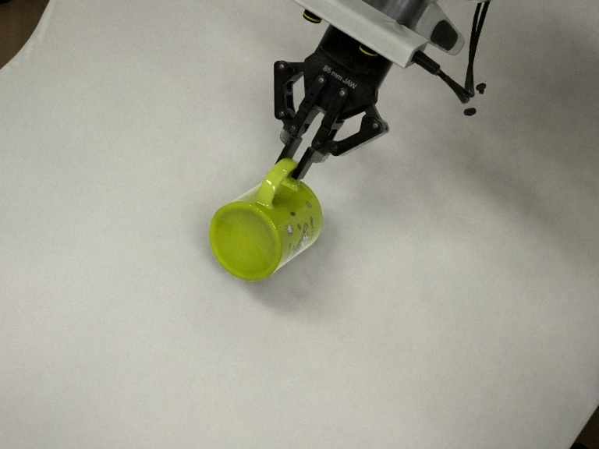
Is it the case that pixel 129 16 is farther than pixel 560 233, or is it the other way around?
pixel 129 16

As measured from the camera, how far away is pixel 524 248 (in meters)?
1.086

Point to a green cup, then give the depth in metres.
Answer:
(275, 207), 0.976 metres

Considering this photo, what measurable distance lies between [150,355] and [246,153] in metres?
0.259

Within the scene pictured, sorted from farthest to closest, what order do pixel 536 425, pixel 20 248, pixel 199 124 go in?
pixel 199 124 → pixel 20 248 → pixel 536 425

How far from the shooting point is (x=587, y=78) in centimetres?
118.1

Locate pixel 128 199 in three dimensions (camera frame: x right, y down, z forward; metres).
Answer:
(-0.193, -0.029, 1.100)

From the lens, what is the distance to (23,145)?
44.28 inches

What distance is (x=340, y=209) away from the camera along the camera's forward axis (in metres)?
1.101

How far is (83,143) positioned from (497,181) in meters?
0.478

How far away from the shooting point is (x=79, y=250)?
107.2 cm

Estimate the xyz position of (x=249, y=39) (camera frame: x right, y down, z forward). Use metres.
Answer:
(-0.061, -0.226, 1.193)

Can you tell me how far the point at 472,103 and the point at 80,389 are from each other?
55.5 cm

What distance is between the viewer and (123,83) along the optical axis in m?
1.162

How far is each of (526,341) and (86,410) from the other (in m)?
0.467

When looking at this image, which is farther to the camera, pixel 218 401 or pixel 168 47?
pixel 168 47

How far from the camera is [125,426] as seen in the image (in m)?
0.994

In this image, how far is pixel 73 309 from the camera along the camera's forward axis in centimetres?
104.4
